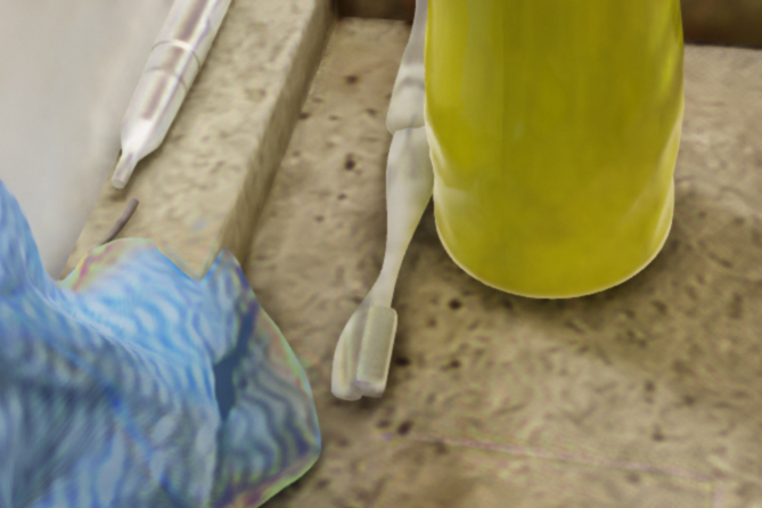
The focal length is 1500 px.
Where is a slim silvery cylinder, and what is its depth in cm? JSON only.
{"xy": [161, 82], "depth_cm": 42.9}
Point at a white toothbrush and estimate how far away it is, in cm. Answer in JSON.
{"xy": [369, 352], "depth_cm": 38.7}
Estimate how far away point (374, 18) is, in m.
0.492
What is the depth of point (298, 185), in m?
0.446
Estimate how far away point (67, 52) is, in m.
0.389
